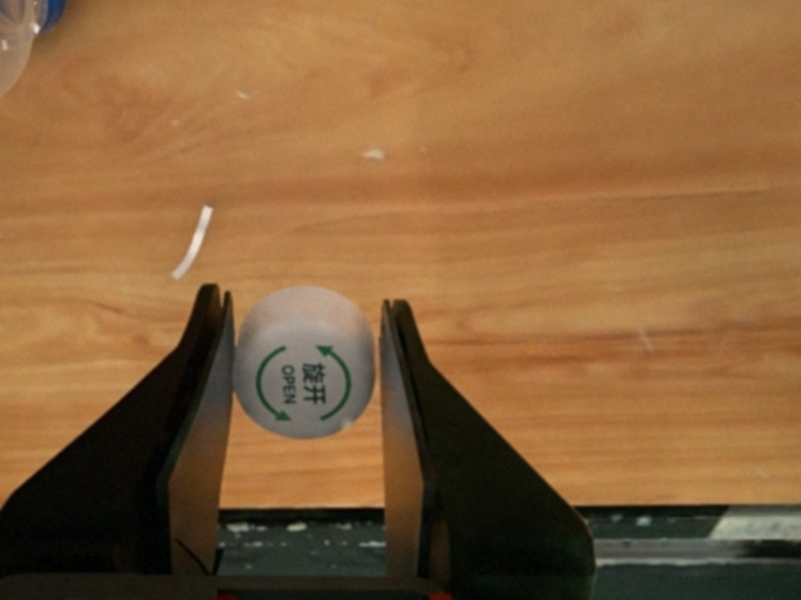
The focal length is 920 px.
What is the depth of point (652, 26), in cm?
27.1
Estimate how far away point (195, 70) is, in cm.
29.7
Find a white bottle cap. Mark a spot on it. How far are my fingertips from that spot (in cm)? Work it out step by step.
Where the fingertips would meet: pixel (306, 363), depth: about 20.1 cm
White bottle cap: pixel (300, 347), depth: about 18.6 cm
Forward = object depth - fingertip depth = 18.6 - 20.1 = -1.5 cm
Right of the fingertips: about -0.1 cm
Down from the fingertips: about -0.5 cm
Straight-line distance = sqrt(forward^2 + right^2 + down^2) = sqrt((-1.5)^2 + (-0.1)^2 + (-0.5)^2) = 1.6 cm
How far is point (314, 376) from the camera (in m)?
0.189
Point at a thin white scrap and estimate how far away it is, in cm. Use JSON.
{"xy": [194, 246], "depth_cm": 31.8}
